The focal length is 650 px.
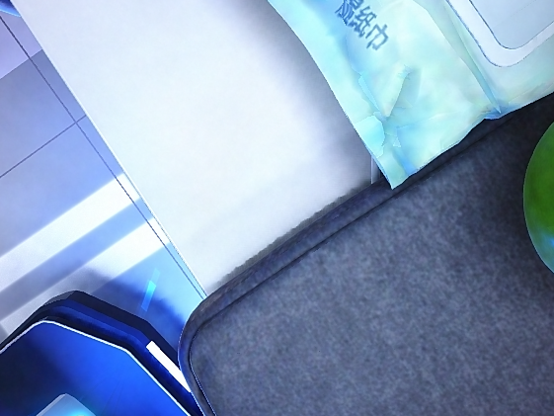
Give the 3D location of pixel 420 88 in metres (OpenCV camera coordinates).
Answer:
(0.054, -0.045, 0.244)

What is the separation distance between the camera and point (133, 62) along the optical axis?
28.7cm

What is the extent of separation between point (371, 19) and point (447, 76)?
3.5 centimetres

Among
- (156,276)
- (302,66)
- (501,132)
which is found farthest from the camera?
(156,276)

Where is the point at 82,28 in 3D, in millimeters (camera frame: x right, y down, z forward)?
(-86, -79, 285)

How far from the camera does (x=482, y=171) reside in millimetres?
266

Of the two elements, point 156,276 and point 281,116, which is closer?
point 281,116

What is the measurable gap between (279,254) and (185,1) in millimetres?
118

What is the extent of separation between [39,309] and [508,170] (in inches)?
33.21

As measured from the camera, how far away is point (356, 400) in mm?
275

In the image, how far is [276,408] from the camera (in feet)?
0.899

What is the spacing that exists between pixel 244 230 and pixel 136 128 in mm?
67

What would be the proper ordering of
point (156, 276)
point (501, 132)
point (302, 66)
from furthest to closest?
point (156, 276), point (302, 66), point (501, 132)

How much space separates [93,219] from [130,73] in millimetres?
791

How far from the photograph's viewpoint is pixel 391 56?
0.244 meters

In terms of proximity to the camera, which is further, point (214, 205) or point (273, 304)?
point (214, 205)

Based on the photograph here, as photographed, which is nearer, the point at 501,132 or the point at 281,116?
the point at 501,132

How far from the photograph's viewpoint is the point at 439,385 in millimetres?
277

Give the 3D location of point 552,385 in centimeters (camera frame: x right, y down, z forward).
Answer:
(11.7, 7.6, 27.8)

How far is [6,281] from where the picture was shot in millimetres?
1052

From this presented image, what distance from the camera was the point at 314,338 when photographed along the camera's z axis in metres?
0.271

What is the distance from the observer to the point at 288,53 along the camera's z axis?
28.7 centimetres

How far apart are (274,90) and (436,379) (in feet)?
0.472
